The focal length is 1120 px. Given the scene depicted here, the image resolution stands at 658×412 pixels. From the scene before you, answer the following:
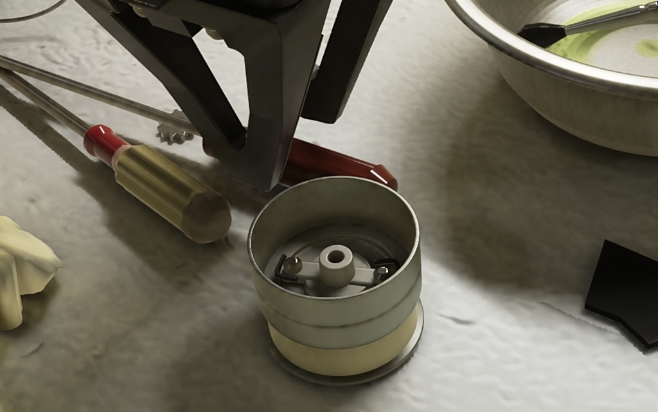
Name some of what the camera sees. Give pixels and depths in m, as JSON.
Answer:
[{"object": "yellow handled screwdriver", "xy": [173, 188], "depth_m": 0.299}, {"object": "reel spool", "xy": [369, 280], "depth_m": 0.262}]

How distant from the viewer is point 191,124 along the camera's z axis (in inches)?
12.78

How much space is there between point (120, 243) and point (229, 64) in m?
0.08

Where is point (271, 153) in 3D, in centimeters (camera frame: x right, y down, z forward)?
(-1.4, -1.3, 27.9)

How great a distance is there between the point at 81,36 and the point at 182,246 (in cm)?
11.2

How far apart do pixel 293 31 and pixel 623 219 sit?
0.376 feet

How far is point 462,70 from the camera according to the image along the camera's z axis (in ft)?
1.14

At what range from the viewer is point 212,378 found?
27.0cm

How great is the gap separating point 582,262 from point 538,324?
0.02m

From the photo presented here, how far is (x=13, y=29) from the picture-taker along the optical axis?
1.267 ft

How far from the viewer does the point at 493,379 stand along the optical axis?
0.859 feet

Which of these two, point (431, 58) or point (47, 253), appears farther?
point (431, 58)

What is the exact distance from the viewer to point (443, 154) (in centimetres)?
32.0

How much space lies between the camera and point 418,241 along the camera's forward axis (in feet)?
0.83

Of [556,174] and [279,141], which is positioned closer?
[279,141]

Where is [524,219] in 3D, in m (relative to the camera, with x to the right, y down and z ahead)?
(0.052, 0.004, 0.298)

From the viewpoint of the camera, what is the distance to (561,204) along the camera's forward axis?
301 mm

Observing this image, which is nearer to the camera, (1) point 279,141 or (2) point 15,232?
(1) point 279,141
